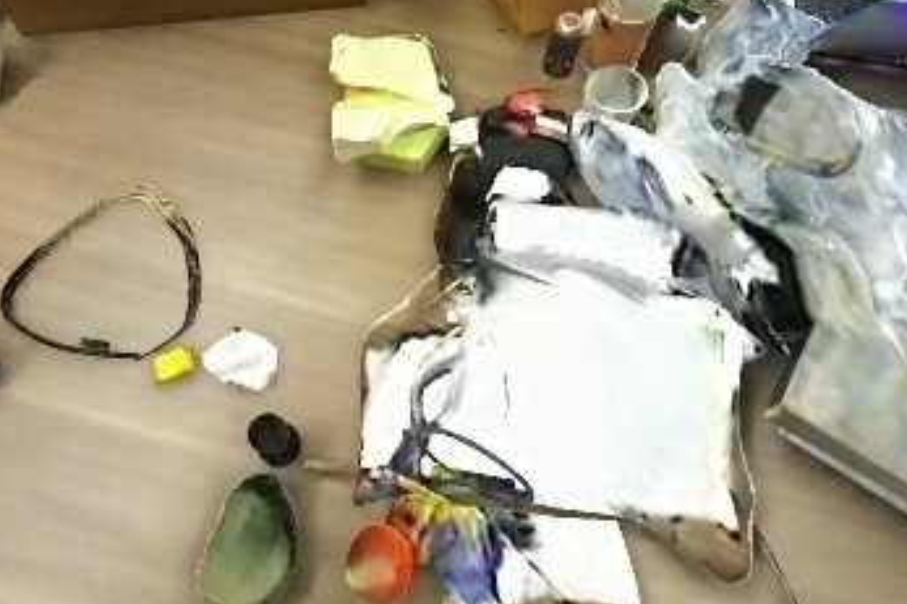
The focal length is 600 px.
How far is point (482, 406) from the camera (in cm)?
58.9
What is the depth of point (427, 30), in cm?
83.5
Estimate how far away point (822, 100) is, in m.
0.545
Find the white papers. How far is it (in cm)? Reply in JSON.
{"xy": [584, 390], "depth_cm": 57.5}
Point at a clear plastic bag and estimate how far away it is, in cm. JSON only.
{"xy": [882, 171], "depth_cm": 59.1}
